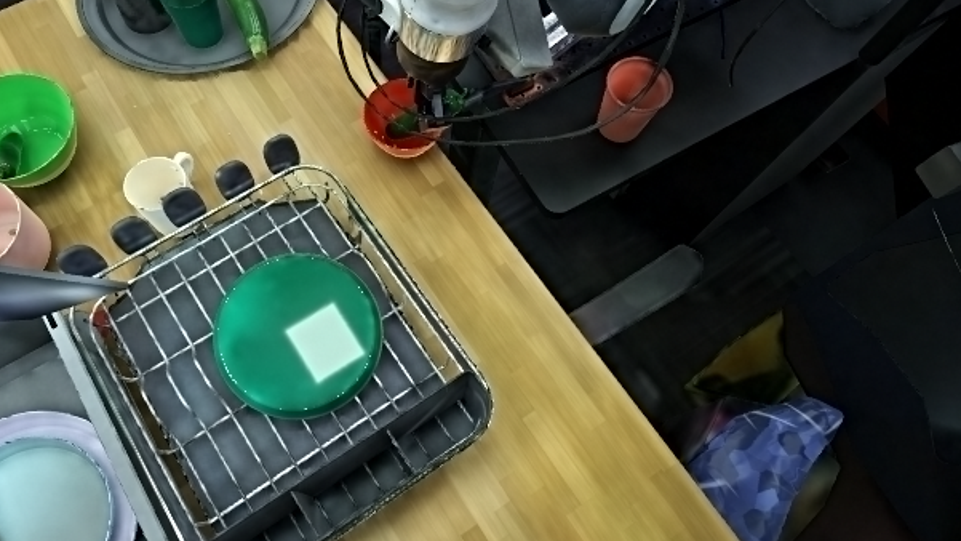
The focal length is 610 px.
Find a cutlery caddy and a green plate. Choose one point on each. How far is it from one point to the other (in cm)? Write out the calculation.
Cutlery caddy: at (325, 485), depth ≈ 61.6 cm
Green plate: at (296, 320), depth ≈ 65.0 cm
Gap across the image ≈ 17.0 cm
Depth gap = 65.0 - 61.6 = 3.4 cm
Total distance = √(gap across the image² + depth gap²) = √(17.0² + 3.4²) = 17.3 cm
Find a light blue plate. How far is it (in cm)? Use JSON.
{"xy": [56, 503], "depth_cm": 66.1}
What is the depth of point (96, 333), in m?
0.715
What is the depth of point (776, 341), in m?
1.438
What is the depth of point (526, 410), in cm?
71.2
